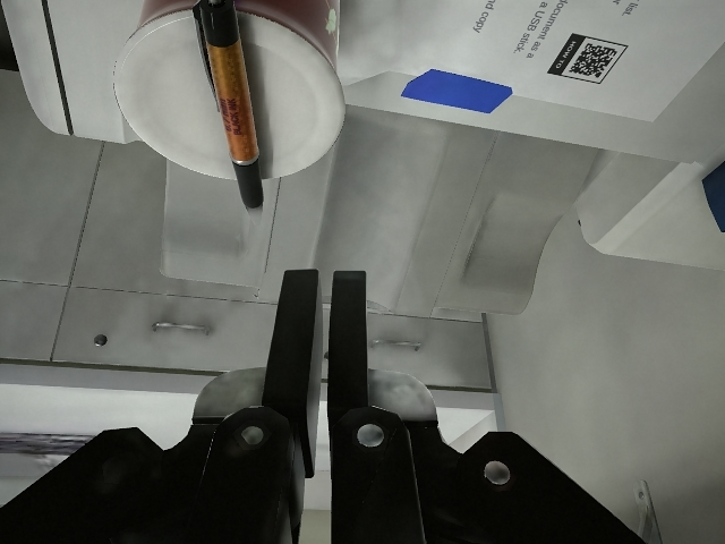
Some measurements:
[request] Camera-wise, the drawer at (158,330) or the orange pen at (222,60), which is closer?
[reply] the orange pen
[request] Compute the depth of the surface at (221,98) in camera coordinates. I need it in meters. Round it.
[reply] about 0.23 m
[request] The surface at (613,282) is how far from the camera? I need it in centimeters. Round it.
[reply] about 103 cm
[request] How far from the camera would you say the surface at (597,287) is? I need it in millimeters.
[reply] about 1068 mm
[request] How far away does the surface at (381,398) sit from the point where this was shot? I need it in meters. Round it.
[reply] about 0.11 m
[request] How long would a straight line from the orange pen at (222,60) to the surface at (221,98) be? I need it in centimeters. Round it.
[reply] about 2 cm
